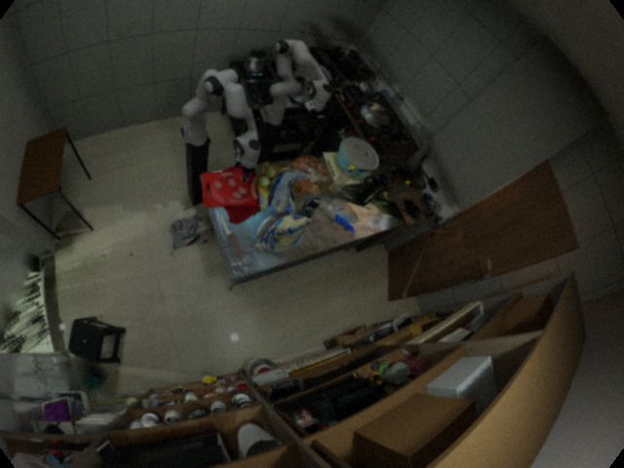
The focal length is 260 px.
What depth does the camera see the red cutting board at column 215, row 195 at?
The distance between the camera and the red cutting board at column 215, row 195 comes out to 1.576 m.
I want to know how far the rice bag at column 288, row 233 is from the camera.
The rice bag at column 288, row 233 appears at a camera distance of 1.354 m.
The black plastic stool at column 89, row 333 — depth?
Looking through the camera, the black plastic stool at column 89, row 333 is about 1.274 m away.
